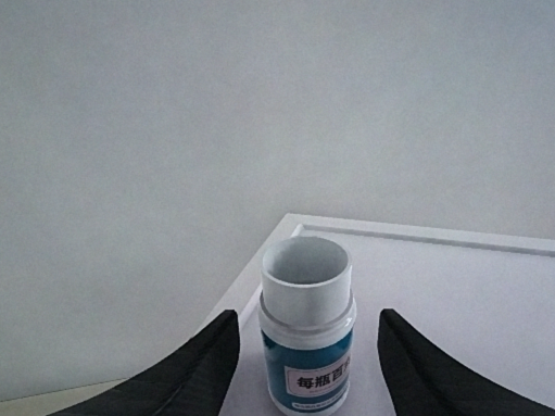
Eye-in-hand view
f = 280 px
[request] When you look at this picture and think about how far things are from the camera, which would you say is nearer, the spot at (17, 90) or the spot at (308, 263)?
[reply] That would be the spot at (308, 263).
[request] I want to know how far the spot at (325, 141) is from the camera.
[reply] Roughly 28.9 cm from the viewpoint.
[request] the depth at the spot at (540, 362)?
[reply] 11.2 cm.
[request] The spot at (512, 383) is how far from the camera?
[reply] Roughly 10.4 cm.
